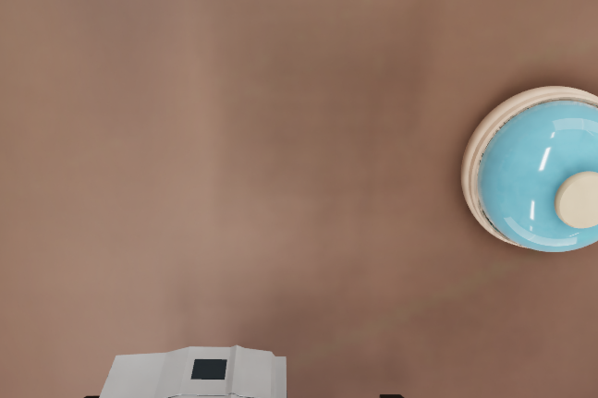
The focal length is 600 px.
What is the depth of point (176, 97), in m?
0.231
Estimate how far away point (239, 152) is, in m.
0.239
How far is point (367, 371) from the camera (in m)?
0.278
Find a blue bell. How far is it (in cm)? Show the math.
Pixel: (550, 188)
Endpoints: (512, 97), (587, 245)
Apparent size = √((587 - 512)² + (245 - 97)²) = 166 px
Physical size ≈ 6.2 cm
Depth = focal length · physical size / apparent size = 600 · 6.2 / 166 = 22.4 cm
